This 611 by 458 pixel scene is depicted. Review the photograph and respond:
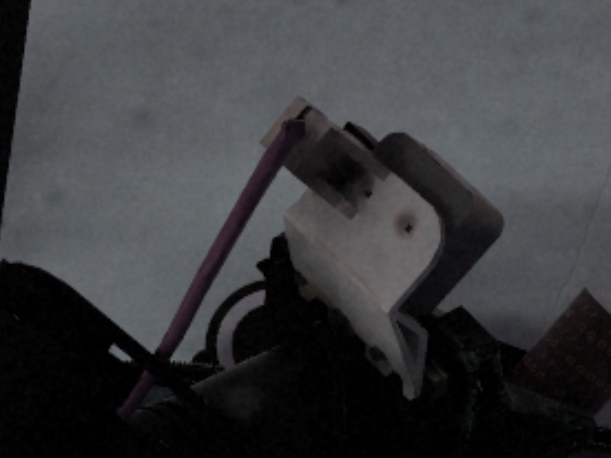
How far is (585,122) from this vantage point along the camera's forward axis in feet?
6.180

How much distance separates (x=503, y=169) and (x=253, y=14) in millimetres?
136

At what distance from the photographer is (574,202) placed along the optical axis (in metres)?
1.874

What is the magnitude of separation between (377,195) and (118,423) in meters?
0.106

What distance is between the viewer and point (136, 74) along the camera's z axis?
196.8 cm

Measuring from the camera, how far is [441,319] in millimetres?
1491

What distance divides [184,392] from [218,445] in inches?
1.95

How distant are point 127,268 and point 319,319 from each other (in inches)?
17.39

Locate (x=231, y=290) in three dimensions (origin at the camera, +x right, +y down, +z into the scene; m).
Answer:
(-0.030, 0.025, 1.918)

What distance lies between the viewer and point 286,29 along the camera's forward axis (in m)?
1.948

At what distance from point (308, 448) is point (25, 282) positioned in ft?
0.380

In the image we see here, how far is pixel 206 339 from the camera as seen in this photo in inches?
72.65

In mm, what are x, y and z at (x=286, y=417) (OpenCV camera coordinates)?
(-6, 59, 1487)

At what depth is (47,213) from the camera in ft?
6.437

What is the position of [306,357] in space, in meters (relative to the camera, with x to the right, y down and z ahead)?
(0.000, 0.041, 1.504)

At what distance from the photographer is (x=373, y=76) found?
1926 mm

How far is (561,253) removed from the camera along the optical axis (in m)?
1.869
